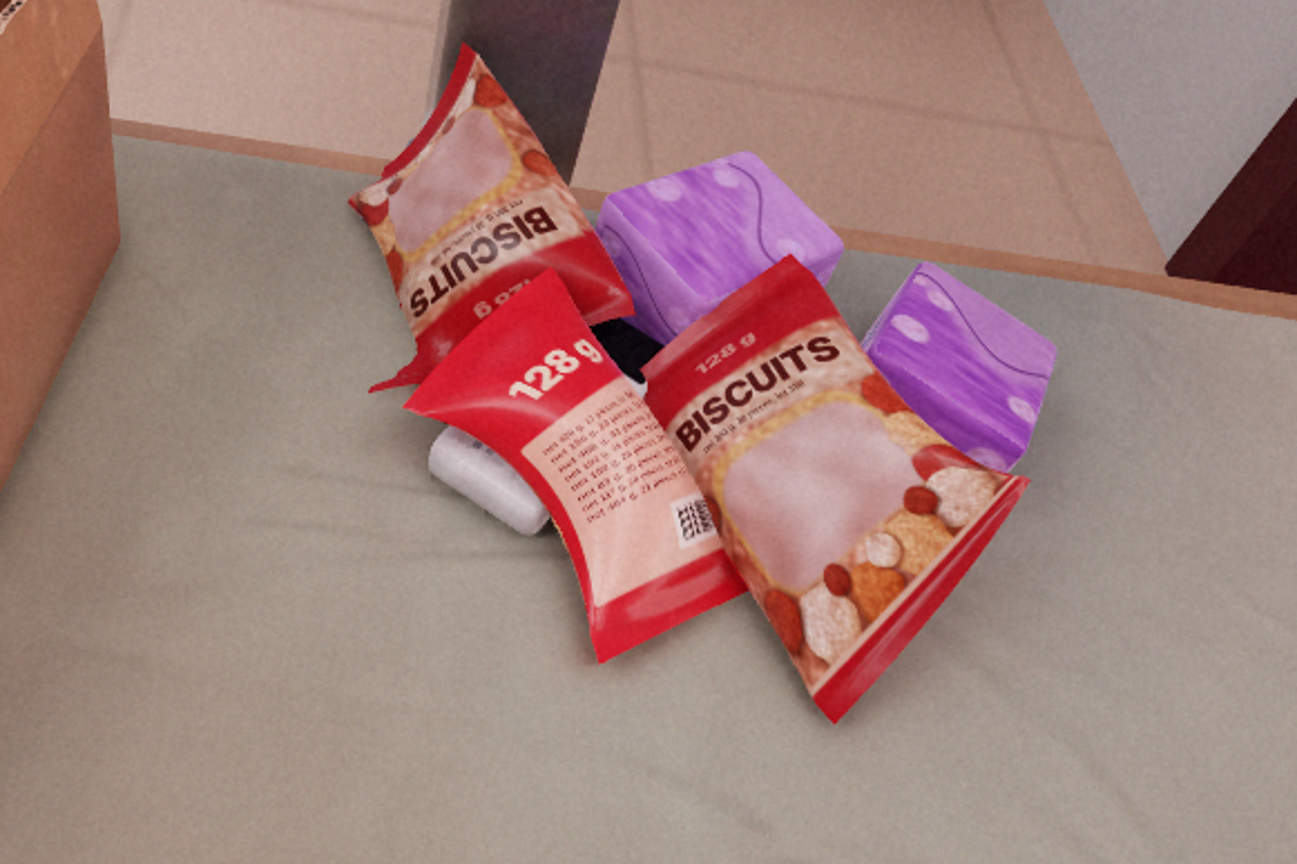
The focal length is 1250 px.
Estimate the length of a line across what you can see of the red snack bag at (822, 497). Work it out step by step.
True size ≈ 20.2 cm
Edges: (665, 348), (937, 607)
Apparent size = √((937 - 665)² + (607 - 348)²) = 376 px
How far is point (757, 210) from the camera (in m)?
0.737
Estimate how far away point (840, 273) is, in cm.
83.3
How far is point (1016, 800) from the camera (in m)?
0.617
